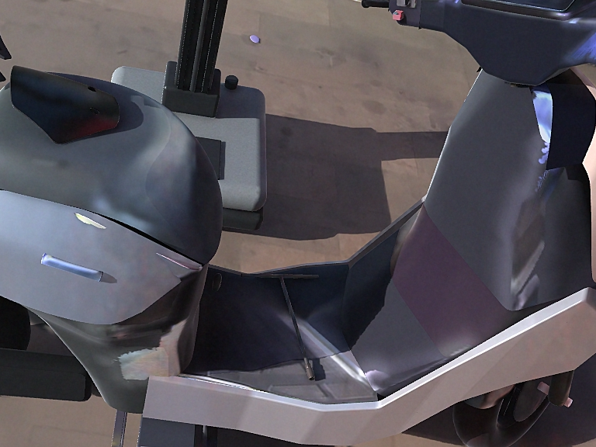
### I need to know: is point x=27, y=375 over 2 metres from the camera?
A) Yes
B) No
B

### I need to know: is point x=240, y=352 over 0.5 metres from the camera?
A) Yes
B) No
A

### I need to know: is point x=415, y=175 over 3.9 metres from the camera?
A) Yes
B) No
B

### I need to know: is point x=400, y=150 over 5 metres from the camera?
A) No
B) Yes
A

